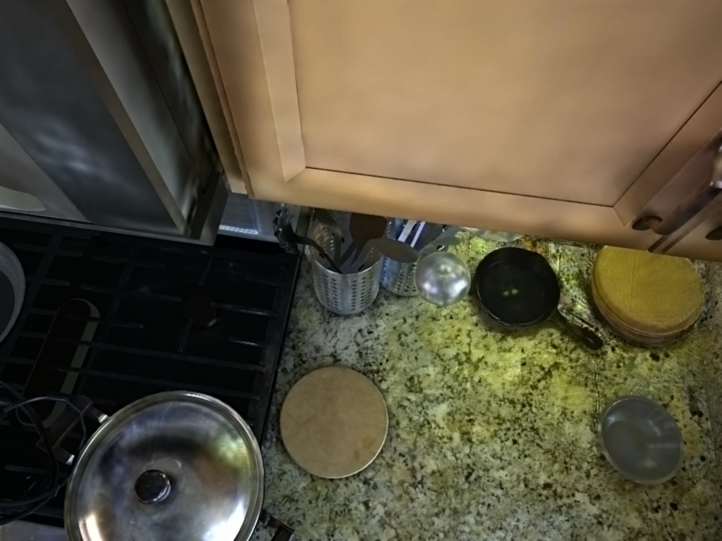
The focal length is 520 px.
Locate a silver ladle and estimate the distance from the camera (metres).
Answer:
[446, 271], 0.720 metres

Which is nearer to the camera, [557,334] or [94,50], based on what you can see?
[94,50]

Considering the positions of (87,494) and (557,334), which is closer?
(87,494)

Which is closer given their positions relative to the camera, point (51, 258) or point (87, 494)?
point (87, 494)

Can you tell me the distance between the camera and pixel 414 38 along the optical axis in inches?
11.29

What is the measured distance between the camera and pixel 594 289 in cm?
92.7

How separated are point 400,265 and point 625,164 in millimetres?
513

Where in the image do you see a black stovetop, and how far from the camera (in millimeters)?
(285, 293), 933 millimeters

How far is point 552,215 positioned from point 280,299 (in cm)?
60.5

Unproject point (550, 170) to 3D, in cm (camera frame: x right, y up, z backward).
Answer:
(13.6, 7.2, -37.2)

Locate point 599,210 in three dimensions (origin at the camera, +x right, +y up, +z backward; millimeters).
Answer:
(187, 47, -405)

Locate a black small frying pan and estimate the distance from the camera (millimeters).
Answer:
(527, 280), 981 millimeters

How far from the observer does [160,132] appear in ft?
1.108

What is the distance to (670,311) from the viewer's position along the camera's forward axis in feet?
2.929

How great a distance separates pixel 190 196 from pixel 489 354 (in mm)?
665

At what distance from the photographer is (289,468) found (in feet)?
2.724

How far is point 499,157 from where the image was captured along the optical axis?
1.205 ft

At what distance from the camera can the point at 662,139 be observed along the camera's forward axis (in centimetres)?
33.1

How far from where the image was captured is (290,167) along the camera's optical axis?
0.403 meters

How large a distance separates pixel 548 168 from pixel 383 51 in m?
0.152

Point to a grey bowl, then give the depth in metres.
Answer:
(622, 427), 0.873 metres

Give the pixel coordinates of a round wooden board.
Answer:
(345,433)
